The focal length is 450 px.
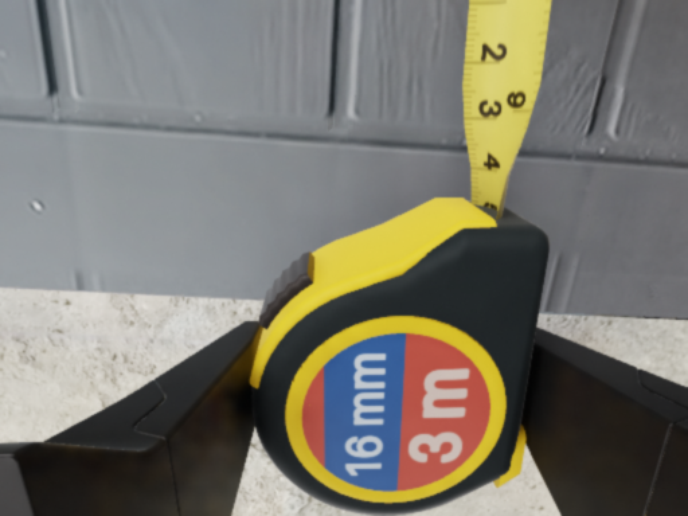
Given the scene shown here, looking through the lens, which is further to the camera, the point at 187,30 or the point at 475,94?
the point at 187,30

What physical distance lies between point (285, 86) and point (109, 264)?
8.1cm

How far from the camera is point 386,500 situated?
9.3cm

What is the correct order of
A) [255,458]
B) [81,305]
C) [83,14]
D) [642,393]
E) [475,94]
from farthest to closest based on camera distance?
[255,458], [81,305], [83,14], [475,94], [642,393]

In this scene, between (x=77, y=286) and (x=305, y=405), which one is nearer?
(x=305, y=405)

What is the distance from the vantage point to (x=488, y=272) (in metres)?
0.078

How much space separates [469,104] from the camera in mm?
89

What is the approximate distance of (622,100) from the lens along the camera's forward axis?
13.6cm

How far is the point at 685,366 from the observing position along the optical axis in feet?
3.277

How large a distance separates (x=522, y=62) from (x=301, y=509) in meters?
1.219

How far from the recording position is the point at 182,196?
141 millimetres

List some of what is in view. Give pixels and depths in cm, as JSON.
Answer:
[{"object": "tape measure", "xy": [405, 312], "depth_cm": 8.0}]

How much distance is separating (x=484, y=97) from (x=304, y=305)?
0.053 meters

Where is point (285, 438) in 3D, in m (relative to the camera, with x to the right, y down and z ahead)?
(-0.011, 0.035, 0.087)

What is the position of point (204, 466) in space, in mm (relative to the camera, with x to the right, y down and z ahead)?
(-21, 32, 69)

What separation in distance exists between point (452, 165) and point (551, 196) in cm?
3.5

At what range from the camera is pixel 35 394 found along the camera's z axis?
969mm

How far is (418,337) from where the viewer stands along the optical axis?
81mm
